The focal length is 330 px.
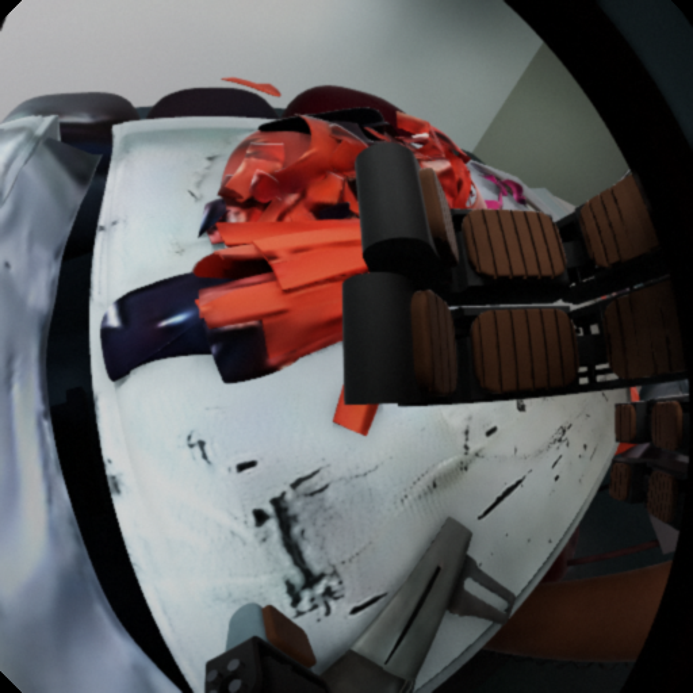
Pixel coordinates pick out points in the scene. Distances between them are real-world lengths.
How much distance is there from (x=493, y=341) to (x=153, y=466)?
168 millimetres

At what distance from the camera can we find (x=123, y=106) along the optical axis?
2.334ft

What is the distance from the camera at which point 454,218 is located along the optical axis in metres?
0.071

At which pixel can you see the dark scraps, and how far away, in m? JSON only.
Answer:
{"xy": [157, 311], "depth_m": 0.188}

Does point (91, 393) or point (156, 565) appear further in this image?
point (91, 393)

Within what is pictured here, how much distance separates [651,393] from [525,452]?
3.118 feet

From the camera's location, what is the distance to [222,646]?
10.5cm

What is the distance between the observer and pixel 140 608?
54.9 cm

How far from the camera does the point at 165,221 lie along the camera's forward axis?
0.785ft

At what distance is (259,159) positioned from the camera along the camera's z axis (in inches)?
10.78

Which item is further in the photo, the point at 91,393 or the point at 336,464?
the point at 91,393

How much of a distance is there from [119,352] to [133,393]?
0.028 metres

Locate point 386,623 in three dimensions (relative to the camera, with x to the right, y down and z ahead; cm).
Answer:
(2.1, 14.4, 12.7)

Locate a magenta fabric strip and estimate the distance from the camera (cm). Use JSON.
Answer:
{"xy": [516, 187], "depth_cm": 63.8}

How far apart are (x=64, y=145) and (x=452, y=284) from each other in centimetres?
51.5

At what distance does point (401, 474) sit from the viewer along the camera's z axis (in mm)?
192

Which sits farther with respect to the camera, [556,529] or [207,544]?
[556,529]

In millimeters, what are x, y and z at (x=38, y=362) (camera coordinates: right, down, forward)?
(-256, 13, 186)

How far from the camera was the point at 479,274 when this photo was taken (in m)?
0.065
